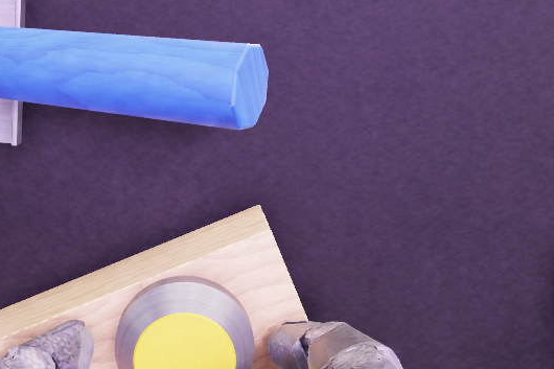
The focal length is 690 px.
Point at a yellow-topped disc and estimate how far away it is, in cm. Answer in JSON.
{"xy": [197, 368], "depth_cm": 20.6}
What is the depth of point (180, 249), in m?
0.235
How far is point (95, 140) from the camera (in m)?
0.245
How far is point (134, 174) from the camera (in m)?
0.247
